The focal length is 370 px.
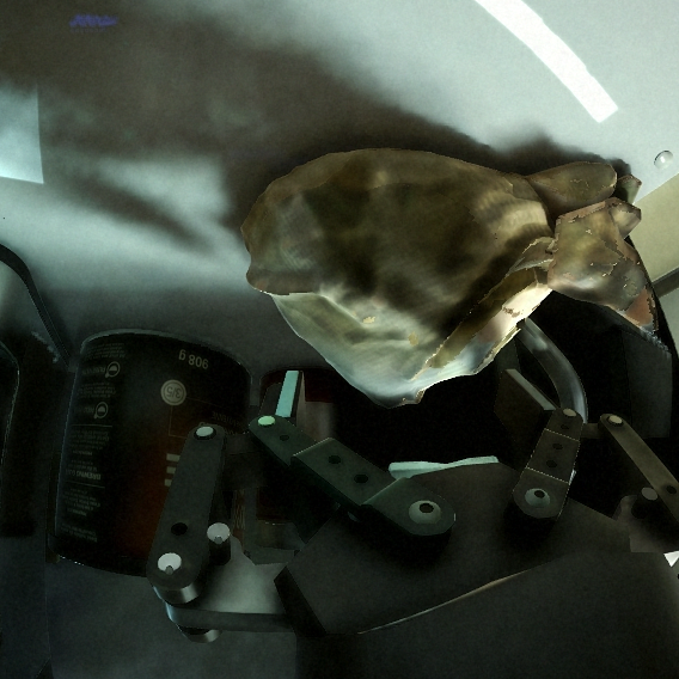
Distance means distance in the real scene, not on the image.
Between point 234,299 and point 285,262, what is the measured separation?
9.3 centimetres

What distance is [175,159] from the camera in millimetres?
118

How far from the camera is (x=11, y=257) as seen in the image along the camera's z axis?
0.473ft

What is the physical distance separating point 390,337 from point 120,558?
20.0 centimetres

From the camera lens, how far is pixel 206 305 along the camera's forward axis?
8.36 inches

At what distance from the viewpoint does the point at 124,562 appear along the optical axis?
167mm

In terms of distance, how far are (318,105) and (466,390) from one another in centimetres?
18.9

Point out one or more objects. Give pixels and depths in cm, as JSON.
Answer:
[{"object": "jug", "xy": [543, 343], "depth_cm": 25.7}, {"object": "crumpled bag", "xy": [398, 231], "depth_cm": 10.6}]

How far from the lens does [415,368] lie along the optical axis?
0.478 ft

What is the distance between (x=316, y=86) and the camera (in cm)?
9.7

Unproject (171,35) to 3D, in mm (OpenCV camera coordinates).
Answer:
(-48, -88, 74)

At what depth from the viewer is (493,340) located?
146 mm

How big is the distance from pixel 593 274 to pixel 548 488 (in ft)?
0.294

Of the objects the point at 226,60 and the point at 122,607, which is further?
the point at 122,607

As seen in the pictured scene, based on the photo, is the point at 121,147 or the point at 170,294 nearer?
the point at 121,147

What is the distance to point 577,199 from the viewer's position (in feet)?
0.354

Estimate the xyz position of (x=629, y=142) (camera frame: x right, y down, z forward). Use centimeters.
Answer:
(11.3, -7.8, 10.1)

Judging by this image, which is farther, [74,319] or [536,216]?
[74,319]
